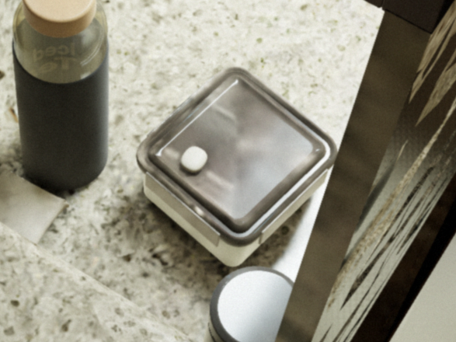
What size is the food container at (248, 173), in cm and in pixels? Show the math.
Physical size ≈ 12.9 cm
Edges: (174, 220), (291, 103)
Size in pixels = √((291 − 174)² + (220 − 103)²) = 165 px
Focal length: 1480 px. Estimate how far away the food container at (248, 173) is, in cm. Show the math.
Depth = focal length × physical size ÷ size in pixels = 1480 × 12.9 ÷ 165 = 115.7 cm
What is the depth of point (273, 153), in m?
1.130
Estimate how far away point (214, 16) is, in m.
1.266
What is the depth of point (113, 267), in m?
1.161
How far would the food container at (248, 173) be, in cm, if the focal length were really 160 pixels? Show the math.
Depth = focal length × physical size ÷ size in pixels = 160 × 12.9 ÷ 165 = 12.5 cm
